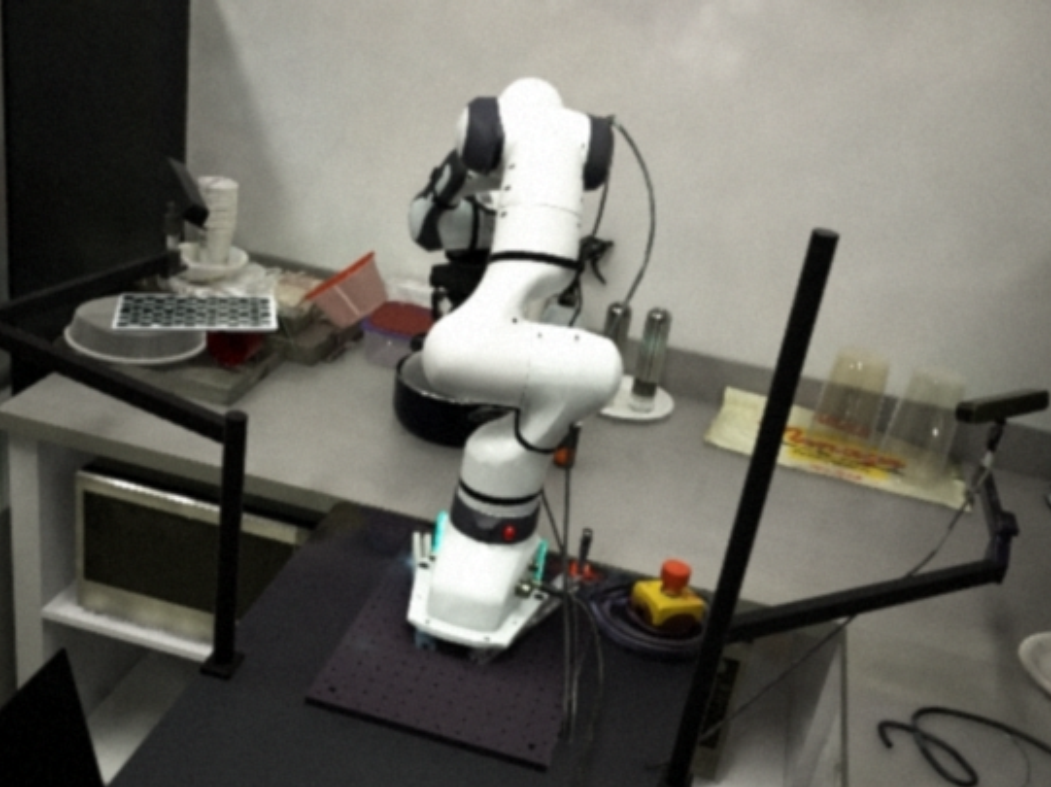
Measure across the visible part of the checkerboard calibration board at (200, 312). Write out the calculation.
Actual span ~ 29.9 cm
Edge pixels: (116, 312), (275, 312)
Span in pixels = 275 - 116 = 159 px
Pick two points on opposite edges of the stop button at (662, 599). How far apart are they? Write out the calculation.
Actual span ~ 9.6 cm
Edge pixels: (633, 599), (701, 599)
Span in pixels = 701 - 633 = 68 px
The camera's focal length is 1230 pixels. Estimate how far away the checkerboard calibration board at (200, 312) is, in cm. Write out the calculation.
Depth = focal length * actual span / span in pixels = 1230 * 29.9 / 159 = 231.3 cm
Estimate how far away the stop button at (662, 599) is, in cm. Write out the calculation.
Depth = focal length * actual span / span in pixels = 1230 * 9.6 / 68 = 173.6 cm
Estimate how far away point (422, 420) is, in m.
2.223
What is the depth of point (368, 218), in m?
2.673
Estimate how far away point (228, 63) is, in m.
2.604
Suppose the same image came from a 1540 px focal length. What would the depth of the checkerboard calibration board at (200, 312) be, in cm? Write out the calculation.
Depth = focal length * actual span / span in pixels = 1540 * 29.9 / 159 = 289.6 cm
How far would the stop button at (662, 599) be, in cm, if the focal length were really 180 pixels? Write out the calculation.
Depth = focal length * actual span / span in pixels = 180 * 9.6 / 68 = 25.4 cm
